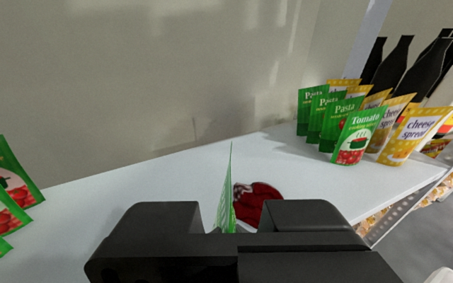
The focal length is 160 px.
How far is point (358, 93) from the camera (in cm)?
47.8
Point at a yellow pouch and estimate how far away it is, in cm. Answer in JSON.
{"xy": [426, 119], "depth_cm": 34.6}
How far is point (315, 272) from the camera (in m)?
0.03
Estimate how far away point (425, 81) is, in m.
0.47
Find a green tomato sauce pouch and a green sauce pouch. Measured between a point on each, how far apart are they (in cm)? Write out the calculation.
Green tomato sauce pouch: at (221, 218), depth ≈ 12.6 cm
Green sauce pouch: at (351, 155), depth ≈ 40.0 cm
Gap in the image plane ≈ 30.9 cm
Depth gap = 40.0 − 12.6 = 27.4 cm
Total distance = √(gap in the image plane² + depth gap²) = √(30.9² + 27.4²) = 41.3 cm
